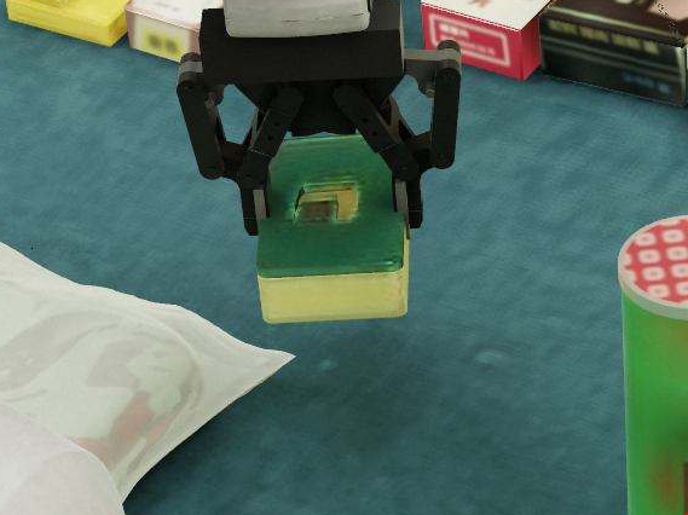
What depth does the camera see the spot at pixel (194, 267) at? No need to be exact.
1.7 meters
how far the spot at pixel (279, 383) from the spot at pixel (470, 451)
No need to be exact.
0.1 meters
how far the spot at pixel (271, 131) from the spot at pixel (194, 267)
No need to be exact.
0.2 meters
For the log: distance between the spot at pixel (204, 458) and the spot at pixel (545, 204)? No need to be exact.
0.3 meters
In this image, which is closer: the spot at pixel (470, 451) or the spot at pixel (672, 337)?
The spot at pixel (672, 337)
